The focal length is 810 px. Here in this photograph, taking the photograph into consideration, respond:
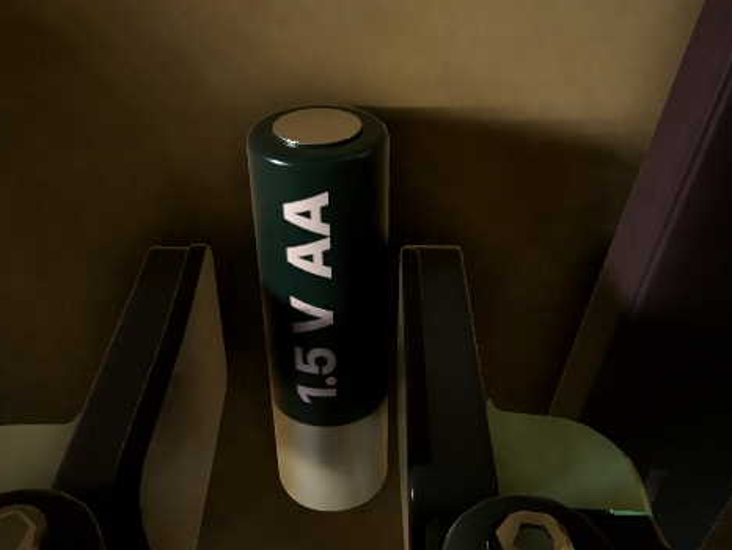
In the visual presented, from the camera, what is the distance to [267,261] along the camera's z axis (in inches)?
3.31

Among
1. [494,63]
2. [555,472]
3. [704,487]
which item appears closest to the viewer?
[555,472]

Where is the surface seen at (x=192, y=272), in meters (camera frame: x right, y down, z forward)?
(-0.018, 0.000, 0.086)

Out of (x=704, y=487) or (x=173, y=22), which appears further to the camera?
(x=704, y=487)

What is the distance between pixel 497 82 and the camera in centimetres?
8.8

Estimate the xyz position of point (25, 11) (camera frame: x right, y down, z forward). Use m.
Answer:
(-0.033, -0.026, 0.079)

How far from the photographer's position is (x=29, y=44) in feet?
0.26

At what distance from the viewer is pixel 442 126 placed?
0.296 ft

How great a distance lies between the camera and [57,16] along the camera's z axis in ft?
0.26

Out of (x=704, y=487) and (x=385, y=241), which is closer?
(x=385, y=241)

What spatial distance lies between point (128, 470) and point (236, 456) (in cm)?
5.3

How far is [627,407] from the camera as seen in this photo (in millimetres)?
99

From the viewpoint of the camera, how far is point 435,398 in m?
0.07

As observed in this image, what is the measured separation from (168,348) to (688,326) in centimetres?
5.7

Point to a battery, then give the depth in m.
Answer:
[318, 428], 0.094 m

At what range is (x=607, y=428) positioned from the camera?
3.95 inches

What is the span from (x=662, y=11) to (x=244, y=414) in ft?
0.23

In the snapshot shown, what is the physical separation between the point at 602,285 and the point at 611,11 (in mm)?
30
